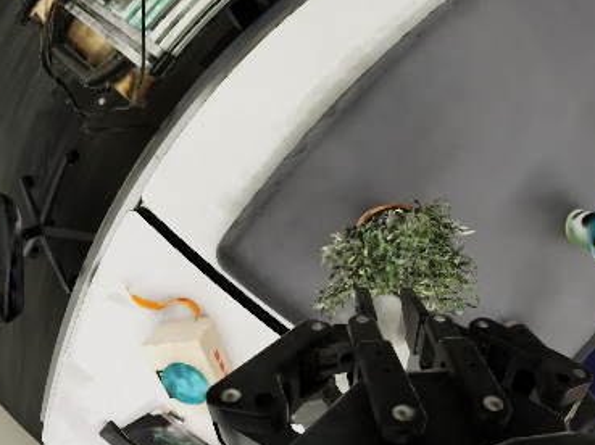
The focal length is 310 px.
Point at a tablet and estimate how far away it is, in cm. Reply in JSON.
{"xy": [163, 440], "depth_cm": 49.3}
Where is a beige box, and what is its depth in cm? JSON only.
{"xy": [187, 345], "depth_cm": 35.0}
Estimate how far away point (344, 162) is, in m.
0.33
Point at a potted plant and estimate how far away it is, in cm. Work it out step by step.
Location: (387, 266)
Endpoints: (330, 264), (465, 255)
Span in pixels = √((465 - 330)² + (264 - 255)²) = 135 px
Real span ≈ 11.6 cm
Distance from the camera = focal length · real span / span in pixels = 310 · 11.6 / 135 = 26.6 cm
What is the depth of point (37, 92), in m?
0.81
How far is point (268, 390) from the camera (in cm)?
8.1
